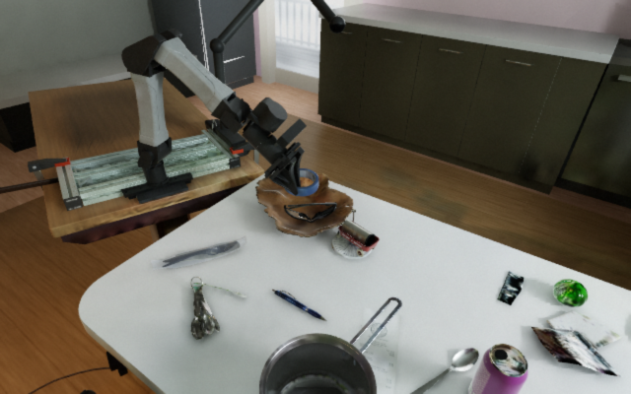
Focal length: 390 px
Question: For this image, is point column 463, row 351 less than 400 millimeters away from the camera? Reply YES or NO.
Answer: NO

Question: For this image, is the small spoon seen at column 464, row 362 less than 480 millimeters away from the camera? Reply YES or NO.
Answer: NO

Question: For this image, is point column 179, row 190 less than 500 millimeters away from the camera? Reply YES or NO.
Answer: NO

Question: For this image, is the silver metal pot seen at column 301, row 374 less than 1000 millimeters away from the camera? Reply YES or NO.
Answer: YES

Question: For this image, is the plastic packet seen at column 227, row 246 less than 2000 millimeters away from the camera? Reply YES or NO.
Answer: YES

